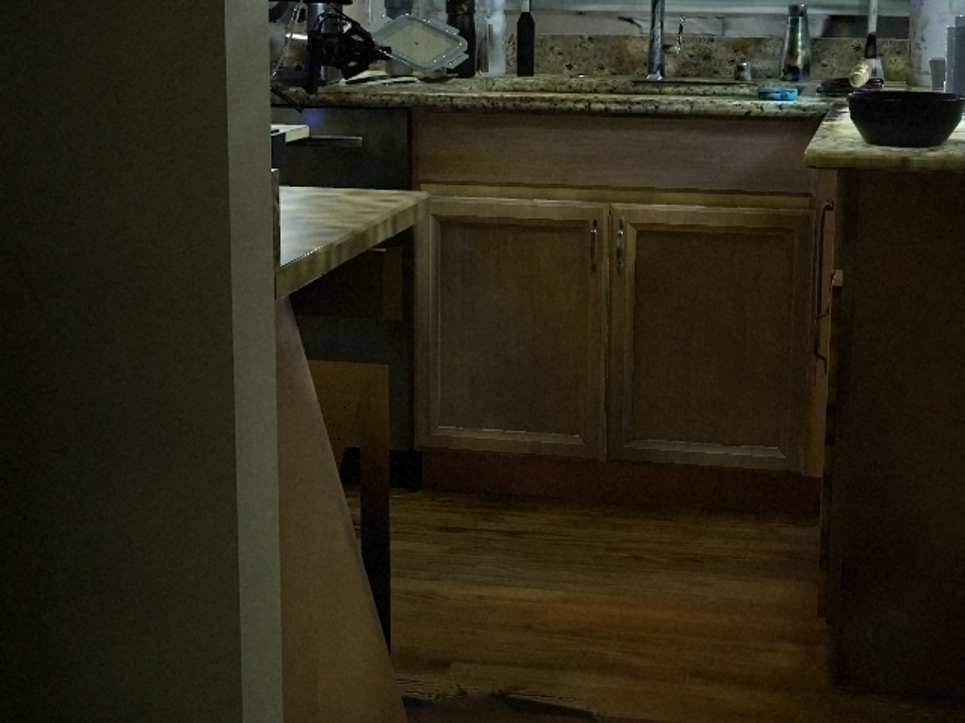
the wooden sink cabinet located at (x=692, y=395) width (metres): 0.43
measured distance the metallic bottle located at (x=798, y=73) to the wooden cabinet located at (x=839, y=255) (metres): 1.40
